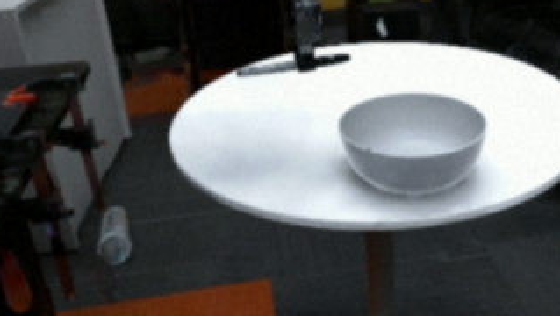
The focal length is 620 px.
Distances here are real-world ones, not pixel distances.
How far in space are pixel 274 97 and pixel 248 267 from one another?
0.91 meters

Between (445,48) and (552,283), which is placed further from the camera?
(552,283)

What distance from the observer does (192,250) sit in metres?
1.90

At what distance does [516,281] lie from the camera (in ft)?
5.29

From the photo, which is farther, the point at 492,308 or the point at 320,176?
the point at 492,308

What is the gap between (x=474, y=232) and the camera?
181.5 centimetres

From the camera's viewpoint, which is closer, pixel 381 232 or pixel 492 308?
pixel 381 232

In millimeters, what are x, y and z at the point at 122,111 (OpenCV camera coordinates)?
(-614, -190, 2540)

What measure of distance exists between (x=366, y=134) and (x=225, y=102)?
0.29m

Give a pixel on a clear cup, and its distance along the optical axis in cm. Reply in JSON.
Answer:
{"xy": [118, 250], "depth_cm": 193.8}

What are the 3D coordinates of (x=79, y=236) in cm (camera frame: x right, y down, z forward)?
(-60.0, 23.0, 201.6)

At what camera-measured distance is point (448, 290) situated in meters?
1.62

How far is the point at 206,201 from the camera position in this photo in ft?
6.98

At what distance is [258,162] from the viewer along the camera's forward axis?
31.50 inches

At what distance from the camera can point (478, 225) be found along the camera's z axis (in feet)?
6.04

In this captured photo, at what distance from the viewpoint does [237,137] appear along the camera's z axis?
2.851 feet

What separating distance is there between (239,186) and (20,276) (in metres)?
0.35

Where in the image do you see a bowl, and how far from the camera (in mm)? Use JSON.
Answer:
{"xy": [436, 160], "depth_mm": 632}

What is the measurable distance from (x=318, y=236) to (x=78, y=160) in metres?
0.80
